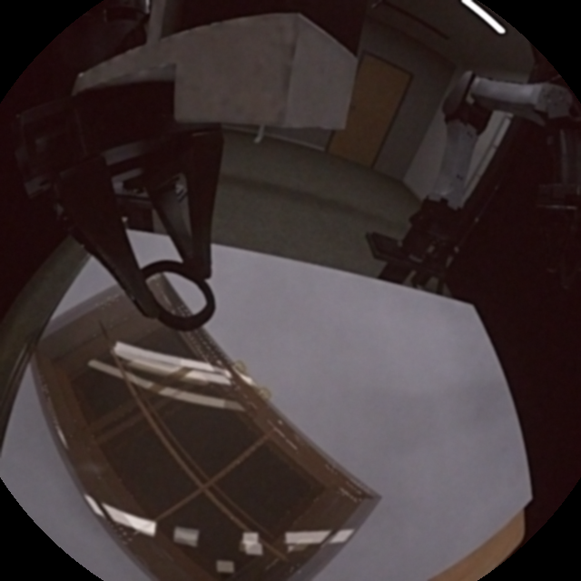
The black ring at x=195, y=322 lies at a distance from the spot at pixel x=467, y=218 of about 153.5 centimetres.
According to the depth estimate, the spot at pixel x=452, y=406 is 27.3 centimetres from the camera.
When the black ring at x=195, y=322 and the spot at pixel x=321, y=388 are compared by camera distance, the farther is the spot at pixel x=321, y=388.
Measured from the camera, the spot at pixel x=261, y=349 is 26.8 centimetres away.
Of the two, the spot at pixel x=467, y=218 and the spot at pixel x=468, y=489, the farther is the spot at pixel x=467, y=218.
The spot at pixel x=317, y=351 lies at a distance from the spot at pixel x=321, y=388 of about 4.9 centimetres.
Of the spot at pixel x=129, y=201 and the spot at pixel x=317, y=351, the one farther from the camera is the spot at pixel x=129, y=201.
